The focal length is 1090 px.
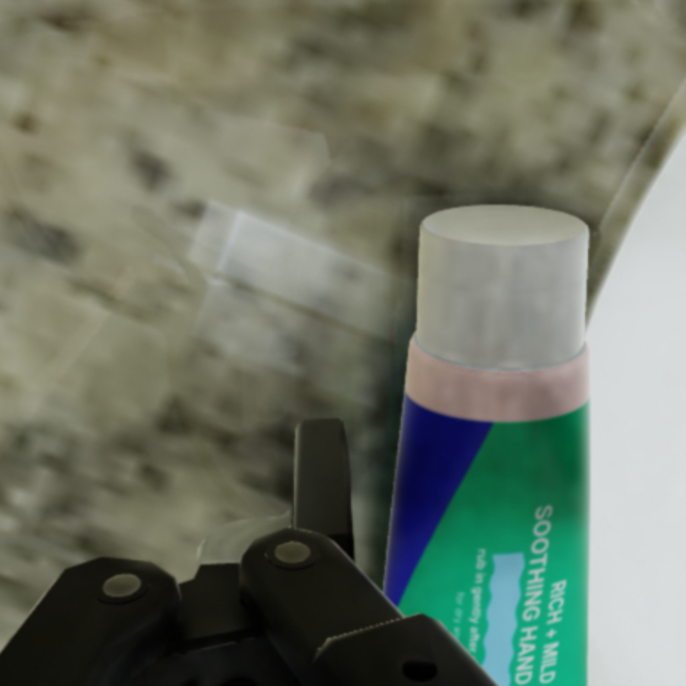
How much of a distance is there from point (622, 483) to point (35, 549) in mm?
183

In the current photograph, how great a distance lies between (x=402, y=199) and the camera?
6.50 inches

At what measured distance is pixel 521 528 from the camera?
0.158 meters

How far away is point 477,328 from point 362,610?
0.163ft

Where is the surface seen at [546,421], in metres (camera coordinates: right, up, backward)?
(0.028, -0.011, -0.151)

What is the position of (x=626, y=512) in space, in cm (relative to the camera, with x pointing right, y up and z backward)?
(8.1, -4.9, -31.4)

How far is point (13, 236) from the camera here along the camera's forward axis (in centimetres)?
16.5

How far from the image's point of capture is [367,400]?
0.173 meters

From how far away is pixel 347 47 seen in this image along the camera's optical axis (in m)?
0.159

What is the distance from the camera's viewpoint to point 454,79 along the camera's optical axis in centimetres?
16.1

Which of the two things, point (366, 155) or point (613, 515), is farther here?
point (613, 515)

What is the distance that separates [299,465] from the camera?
5.78 inches

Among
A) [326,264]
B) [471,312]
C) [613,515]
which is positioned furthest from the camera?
[613,515]

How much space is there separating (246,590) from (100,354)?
6.5 centimetres

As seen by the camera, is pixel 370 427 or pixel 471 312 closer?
pixel 471 312

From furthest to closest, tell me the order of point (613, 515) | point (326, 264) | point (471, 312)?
point (613, 515), point (326, 264), point (471, 312)

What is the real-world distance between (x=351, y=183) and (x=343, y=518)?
0.055 metres

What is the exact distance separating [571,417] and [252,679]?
6.1cm

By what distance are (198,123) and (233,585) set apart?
0.234ft

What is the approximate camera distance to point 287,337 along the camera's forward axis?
170 mm

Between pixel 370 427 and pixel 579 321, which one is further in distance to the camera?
pixel 370 427

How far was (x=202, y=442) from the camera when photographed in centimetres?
17.4

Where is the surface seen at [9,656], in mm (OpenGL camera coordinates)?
(-32, -30, -102)
